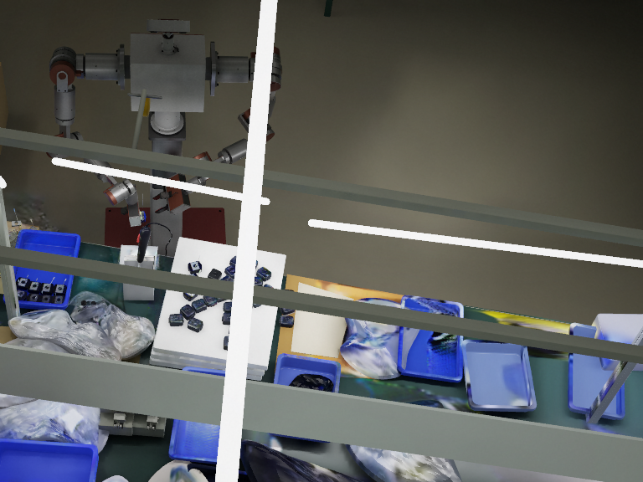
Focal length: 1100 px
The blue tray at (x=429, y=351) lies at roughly 15.1 ft from the camera.
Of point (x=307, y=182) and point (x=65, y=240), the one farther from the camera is point (x=65, y=240).
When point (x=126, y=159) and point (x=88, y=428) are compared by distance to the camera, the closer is point (x=126, y=159).
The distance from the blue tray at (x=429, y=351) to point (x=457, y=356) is 0.4 ft.
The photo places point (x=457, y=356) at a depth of 15.1 ft.
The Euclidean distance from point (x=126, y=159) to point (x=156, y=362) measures 3.7 ft.
